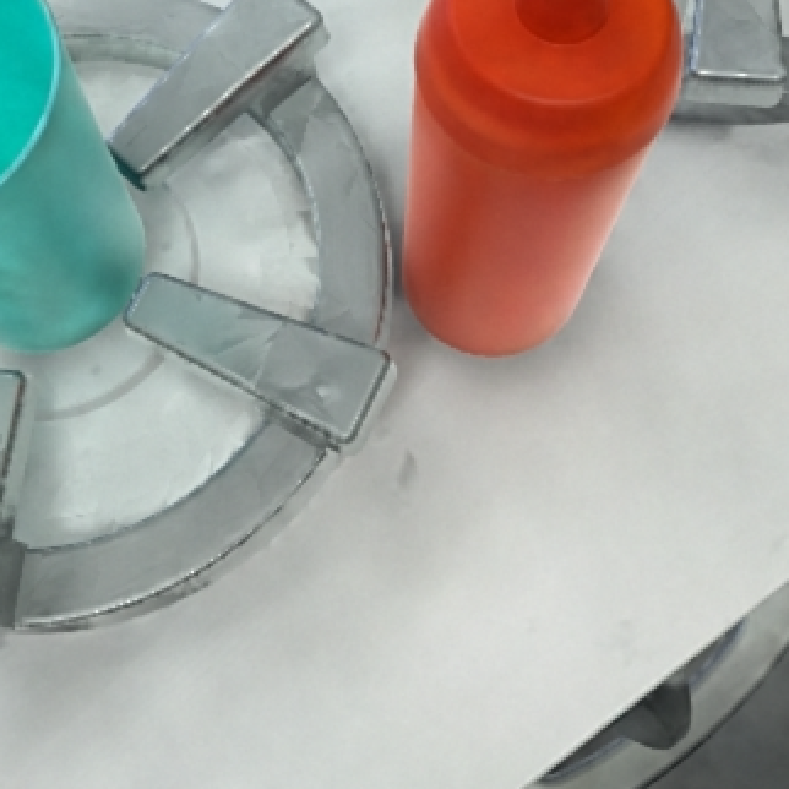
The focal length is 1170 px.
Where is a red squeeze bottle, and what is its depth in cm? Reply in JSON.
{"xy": [525, 236], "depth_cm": 16.7}
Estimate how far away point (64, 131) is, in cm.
16.6
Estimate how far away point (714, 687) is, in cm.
30.2
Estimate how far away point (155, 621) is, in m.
0.21
